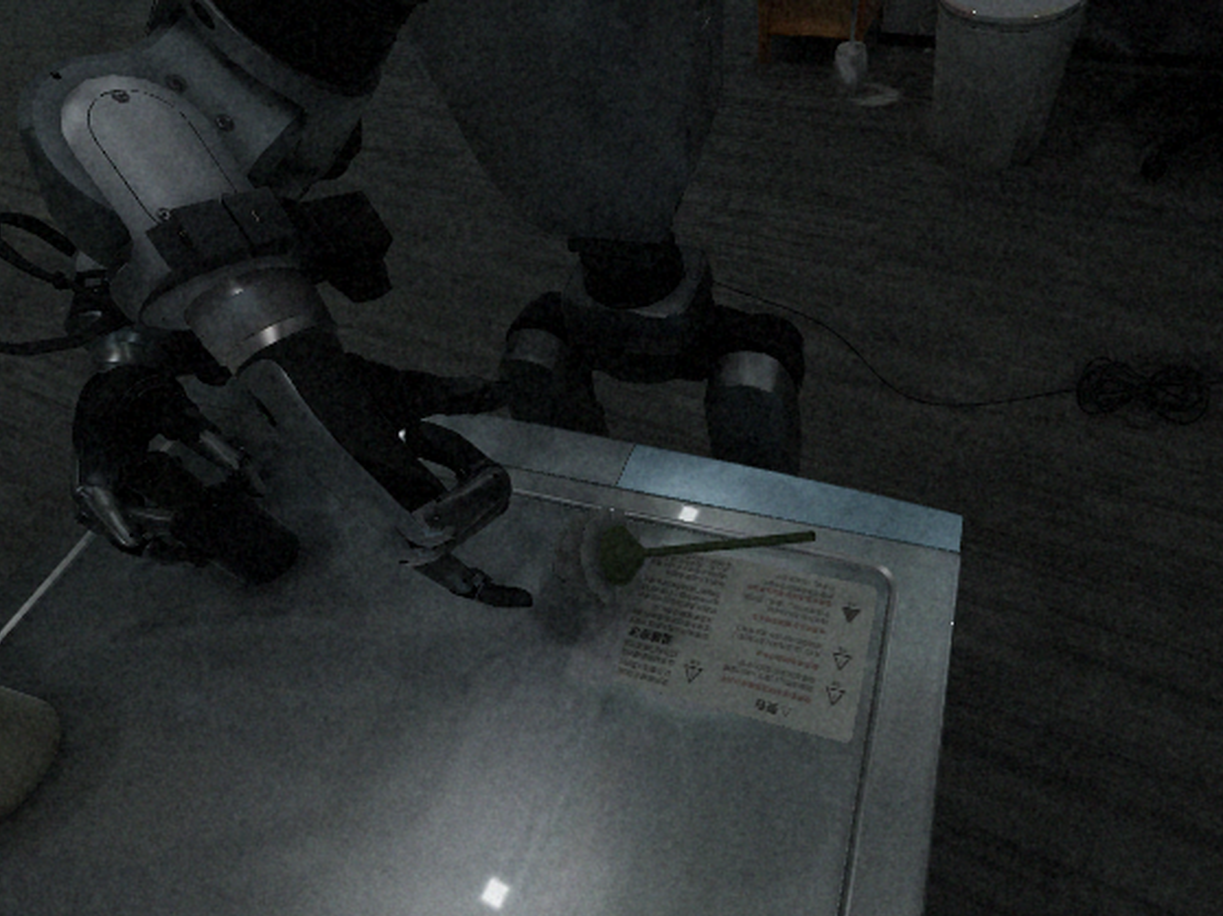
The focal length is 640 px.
teleop here, will the dark bottle at (248, 546) fit between the pads at 97 mm open? True or false?
=> True
please estimate depth for the artificial flower at (606, 564)
(in millimeters)
=> Looks like 337 mm.
Depth to the dark bottle at (248, 546), please. (in millimeters)
=> I'd say 377 mm.
Work out how far the artificial flower at (606, 564) is from the dark bottle at (248, 546). (in millimeters)
=> Around 220 mm.
